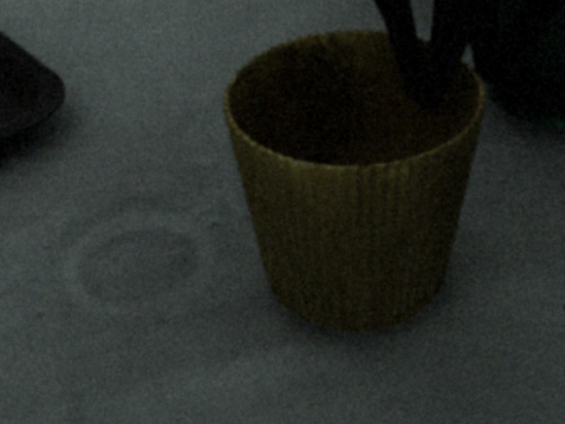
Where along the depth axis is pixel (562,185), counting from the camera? 0.410m
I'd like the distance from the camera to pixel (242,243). 0.393m
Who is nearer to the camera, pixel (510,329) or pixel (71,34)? Pixel (510,329)
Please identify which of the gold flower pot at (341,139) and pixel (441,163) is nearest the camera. Pixel (441,163)
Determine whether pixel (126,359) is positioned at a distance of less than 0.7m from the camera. Yes
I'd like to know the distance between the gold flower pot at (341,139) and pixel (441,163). 0.095m
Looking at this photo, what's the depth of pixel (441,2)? 0.277m
